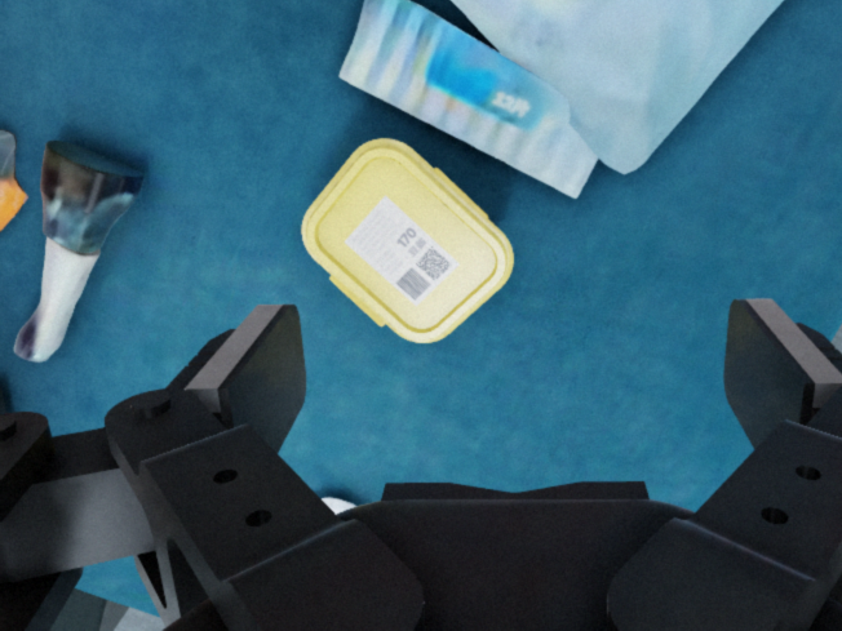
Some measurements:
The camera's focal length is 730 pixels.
Question: What's the approach distance from the fingertips to the point at (772,20) in cm? Just the number.
Answer: 26

Question: is the point at (772,20) on the gripper's right side
Answer: yes

Question: End effector frame, image vertical: up or down toward the point at (772,20)?
Answer: up

Question: What depth would a depth sensor at the camera report for the point at (691,169) in cm? Just the number.
Answer: 40

Question: Fingertips: closer than 10 cm to the point at (526,284)?
Answer: no

Question: How far should you strafe to line up with the point at (691,169) in cm? Just the number. Count right as positive.
Answer: +10

